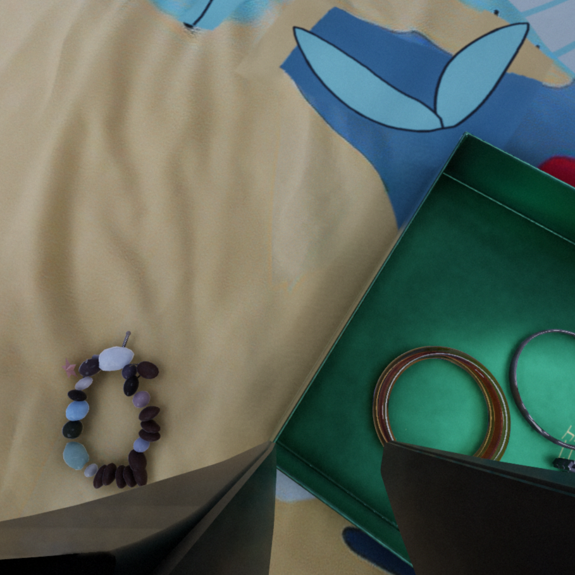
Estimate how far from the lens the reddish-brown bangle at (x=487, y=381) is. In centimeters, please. 15.8 centimeters
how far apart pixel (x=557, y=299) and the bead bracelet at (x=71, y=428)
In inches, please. 11.9 inches
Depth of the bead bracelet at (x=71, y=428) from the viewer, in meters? 0.157 meters
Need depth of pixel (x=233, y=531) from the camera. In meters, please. 0.028 meters
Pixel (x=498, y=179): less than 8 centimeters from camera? no
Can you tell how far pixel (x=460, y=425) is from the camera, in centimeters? 16.3 centimeters
